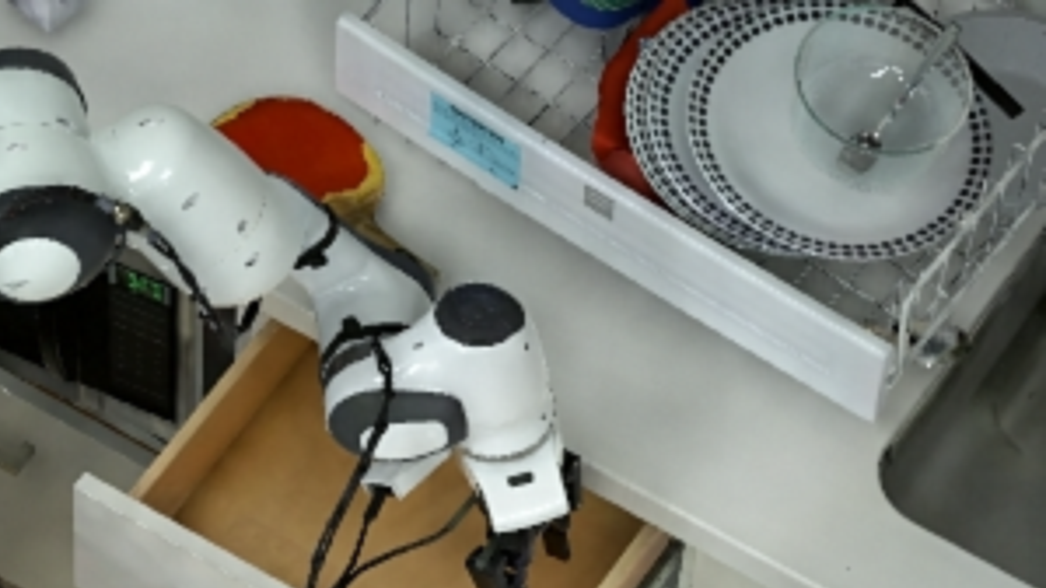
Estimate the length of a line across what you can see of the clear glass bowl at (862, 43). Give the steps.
Actual size ≈ 15.6 cm
Edges: (791, 96), (972, 96)
Size in pixels = 972 - 791 = 181 px
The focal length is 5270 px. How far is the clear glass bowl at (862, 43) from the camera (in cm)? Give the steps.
Distance from the camera = focal length * actual size / size in pixels = 5270 * 15.6 / 181 = 454.2 cm
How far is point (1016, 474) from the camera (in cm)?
456.6
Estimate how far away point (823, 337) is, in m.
4.334
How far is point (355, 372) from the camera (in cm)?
419.0
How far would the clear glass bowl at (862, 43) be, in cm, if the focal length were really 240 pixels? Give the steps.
Distance from the camera = focal length * actual size / size in pixels = 240 * 15.6 / 181 = 20.7 cm
